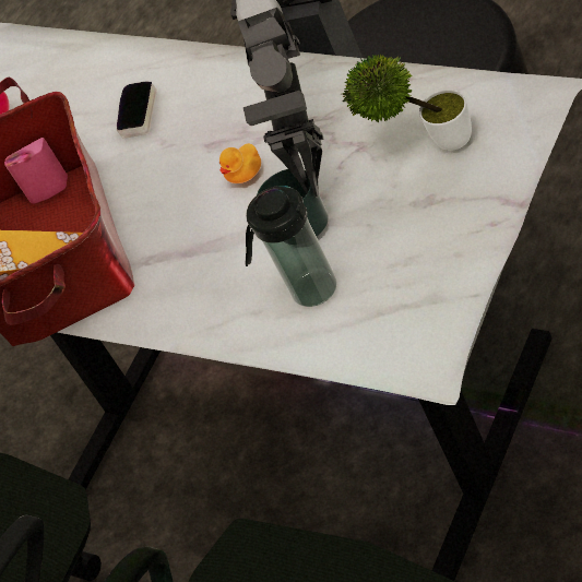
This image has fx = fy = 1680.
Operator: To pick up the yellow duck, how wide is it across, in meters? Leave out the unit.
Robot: 0.07
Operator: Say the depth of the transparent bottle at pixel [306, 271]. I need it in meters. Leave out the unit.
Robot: 2.51
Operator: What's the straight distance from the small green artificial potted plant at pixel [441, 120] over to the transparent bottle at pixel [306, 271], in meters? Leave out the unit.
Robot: 0.34
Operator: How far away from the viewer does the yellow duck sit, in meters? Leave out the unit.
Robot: 2.75
